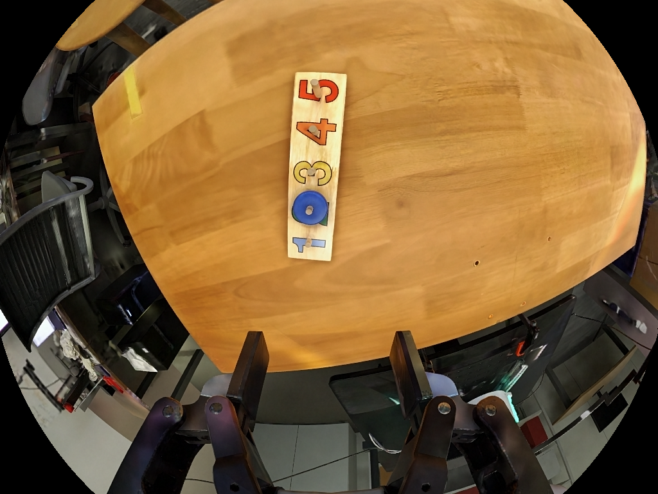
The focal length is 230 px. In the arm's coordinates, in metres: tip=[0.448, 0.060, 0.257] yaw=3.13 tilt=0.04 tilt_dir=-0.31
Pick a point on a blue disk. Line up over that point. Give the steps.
Blue disk: pixel (309, 219)
Spot straight below the gripper: (335, 220)
Offset right in the image ≈ -0.029 m
Offset up in the image ≈ 0.008 m
Image right, in the arm's axes = (cos(yaw), sin(yaw)) = (cos(3.13), sin(3.13)) = (-1.000, 0.012)
Image up, in the arm's axes = (-sin(yaw), cos(yaw)) = (-0.012, -1.000)
Move = offset right × image right + offset up × image up = -0.029 × (-1.000, 0.012) + 0.008 × (-0.012, -1.000) = (0.029, -0.008) m
New position = tip + move = (0.448, 0.060) + (0.029, -0.008) = (0.477, 0.052) m
Distance to move = √(0.029² + (-0.008)²) = 0.030 m
Lined up to begin with (within 0.02 m)? 0.030 ≥ 0.02, so no
